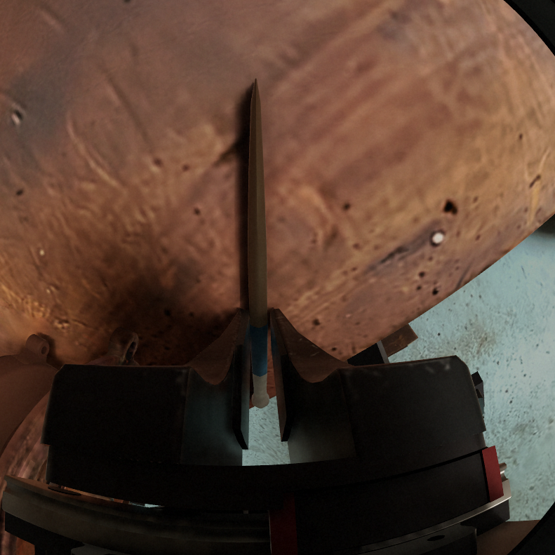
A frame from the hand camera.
(1) How much distance separates the camera from pixel <37, 464>?
Solution: About 59 mm
(2) How much distance separates the camera from pixel <313, 347>?
Solution: About 90 mm
(3) How much distance separates the camera from pixel <249, 549>?
Solution: About 23 mm
(4) How much distance separates the camera from pixel <428, 509>?
Solution: About 23 mm
(5) How much distance separates the camera from pixel <235, 467>?
Solution: About 25 mm
(6) How much distance separates the camera from pixel <283, 386>?
Solution: About 82 mm
(7) Guess how far pixel <365, 551> is from the lens.
Solution: About 23 mm
